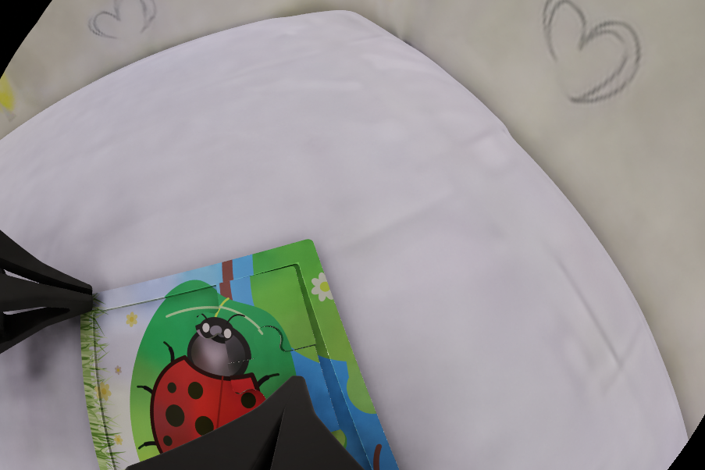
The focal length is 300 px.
How far forward, along the gripper's axis, is the surface at (187, 49) from the tips of the jaws? Approx. 23.2 centimetres.
How far forward, along the gripper's axis, is the surface at (617, 348) from the tips of the jaws? Approx. 1.3 centimetres.
How far forward, along the gripper's axis, is the surface at (37, 247) from the tips of the jaws? Approx. 5.7 centimetres.
Please give the horizontal and the vertical move that line up the jaws with the surface at (37, 247). Move 21.5 centimetres to the left and 2.9 centimetres up to align with the surface at (37, 247).
Give the up/down error between the gripper's forward axis and the surface at (187, 49), measured in the wrist camera view. 23.7 centimetres up relative to the gripper axis.
If I want the fingers aimed exactly at the surface at (617, 348), how do I shift them without going forward? 19.9 centimetres to the right and 2.8 centimetres down should do it.
